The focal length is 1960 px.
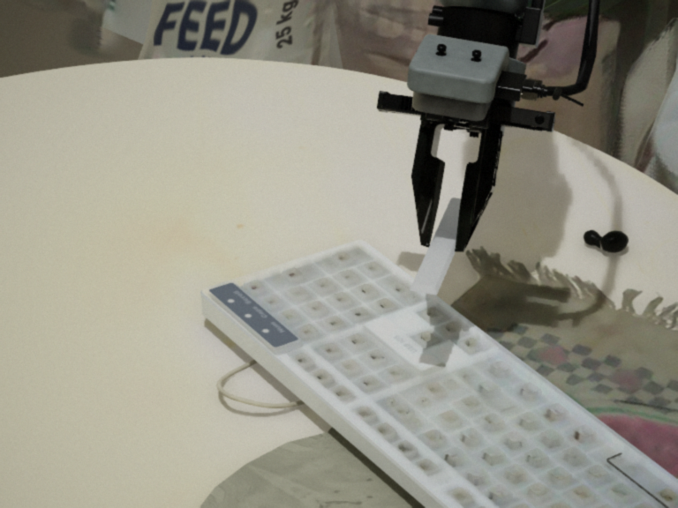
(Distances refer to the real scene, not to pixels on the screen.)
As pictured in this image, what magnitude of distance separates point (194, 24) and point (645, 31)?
0.56 meters

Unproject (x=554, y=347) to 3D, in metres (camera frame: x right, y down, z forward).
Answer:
(0.134, 0.058, 1.215)

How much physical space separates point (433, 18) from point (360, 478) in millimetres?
273

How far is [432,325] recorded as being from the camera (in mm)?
1219

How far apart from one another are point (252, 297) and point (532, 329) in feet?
0.58

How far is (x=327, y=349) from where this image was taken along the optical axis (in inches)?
46.80

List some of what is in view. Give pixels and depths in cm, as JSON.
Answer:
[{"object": "small black earbud", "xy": [617, 244], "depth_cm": 129.5}, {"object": "white keyboard cable", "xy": [241, 369], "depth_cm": 120.4}, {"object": "white spacebar keycap", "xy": [427, 278], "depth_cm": 113.5}]

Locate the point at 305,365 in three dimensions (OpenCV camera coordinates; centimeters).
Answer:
(-2.0, 6.7, 117.0)

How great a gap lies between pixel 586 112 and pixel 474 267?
107.2cm

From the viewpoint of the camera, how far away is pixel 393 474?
1098 millimetres

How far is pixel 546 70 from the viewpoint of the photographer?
7.562 ft

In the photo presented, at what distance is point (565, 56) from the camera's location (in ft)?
7.55

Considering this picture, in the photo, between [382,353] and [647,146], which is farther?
[647,146]

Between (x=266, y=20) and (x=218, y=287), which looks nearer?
(x=218, y=287)

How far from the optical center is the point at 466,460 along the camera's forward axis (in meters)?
1.10

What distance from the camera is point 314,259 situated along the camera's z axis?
127.3cm

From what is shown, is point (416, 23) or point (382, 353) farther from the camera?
point (416, 23)

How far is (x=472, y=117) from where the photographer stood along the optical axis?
3.582ft
